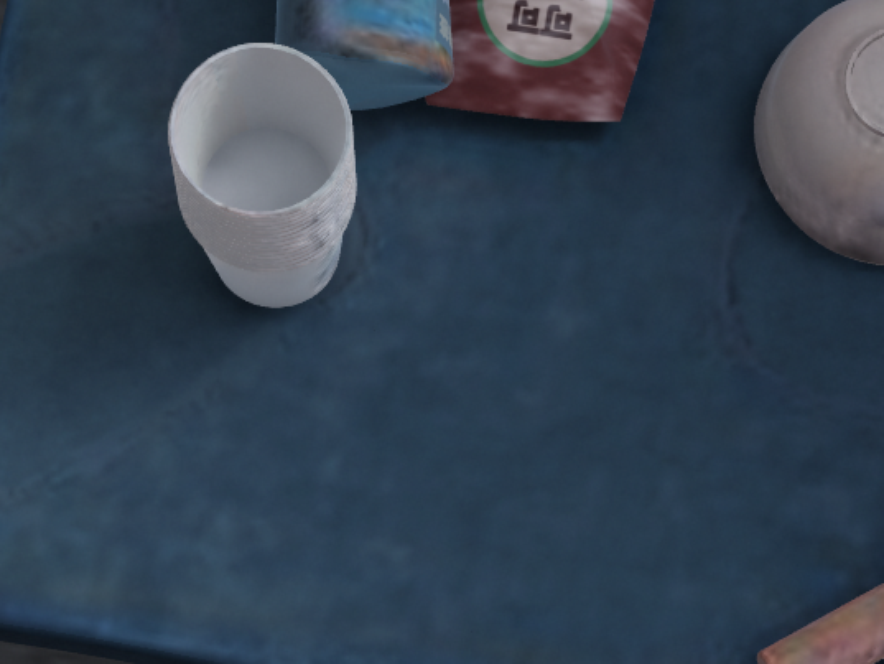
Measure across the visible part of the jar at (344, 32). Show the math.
True size: about 7.4 cm
Endpoints: (276, 32), (451, 32)
Size in pixels = 451 - 276 = 175 px
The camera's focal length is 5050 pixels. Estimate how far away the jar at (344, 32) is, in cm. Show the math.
Depth = focal length * true size / size in pixels = 5050 * 7.4 / 175 = 213.5 cm
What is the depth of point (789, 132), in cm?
213.6
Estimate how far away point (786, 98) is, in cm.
214.0
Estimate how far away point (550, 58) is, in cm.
216.3
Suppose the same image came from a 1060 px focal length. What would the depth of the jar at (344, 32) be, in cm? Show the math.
Depth = focal length * true size / size in pixels = 1060 * 7.4 / 175 = 44.8 cm
